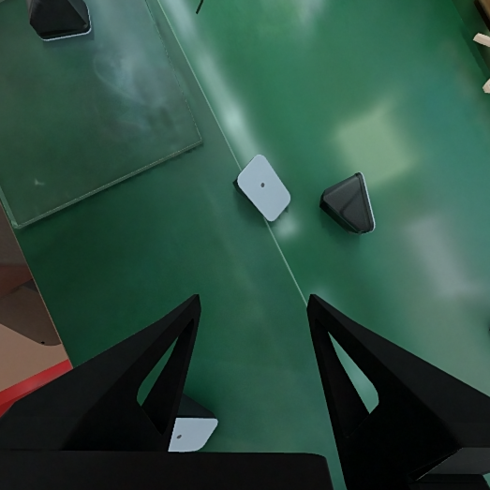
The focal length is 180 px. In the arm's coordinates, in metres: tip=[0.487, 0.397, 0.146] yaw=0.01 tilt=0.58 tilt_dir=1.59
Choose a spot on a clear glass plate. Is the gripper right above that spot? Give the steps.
Clear glass plate: at (48, 120)
Where the gripper would land: (252, 283)
Error right in the picture ≈ -0.277 m
Error up in the picture ≈ 0.211 m
Picture right, in the arm's axes = (cos(yaw), sin(yaw)) = (cos(0.01), sin(0.01)) = (1.000, 0.010)
Picture up, in the arm's axes = (-sin(yaw), cos(yaw)) = (-0.010, 1.000)
Move = error right * picture right + error up * picture up = -0.277 * (1.000, 0.010) + 0.211 * (-0.010, 1.000) = (-0.279, 0.208) m
Goal = tip + move = (0.487, 0.397) + (-0.279, 0.208) = (0.208, 0.605) m
Distance to move = sqrt((-0.279)^2 + 0.208^2) = 0.348 m
Lined up (within 0.02 m)? 0.348 >= 0.02, so no
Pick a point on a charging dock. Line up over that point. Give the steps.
Charging dock: at (257, 186)
Where the gripper would land: (252, 283)
Error right in the picture ≈ 0.002 m
Error up in the picture ≈ 0.114 m
Picture right, in the arm's axes = (cos(yaw), sin(yaw)) = (cos(0.01), sin(0.01)) = (1.000, 0.010)
Picture up, in the arm's axes = (-sin(yaw), cos(yaw)) = (-0.010, 1.000)
Move = error right * picture right + error up * picture up = 0.002 * (1.000, 0.010) + 0.114 * (-0.010, 1.000) = (0.001, 0.114) m
Goal = tip + move = (0.487, 0.397) + (0.001, 0.114) = (0.488, 0.511) m
Distance to move = sqrt(0.001^2 + 0.114^2) = 0.114 m
Lined up already (within 0.02 m)? 0.114 >= 0.02, so no
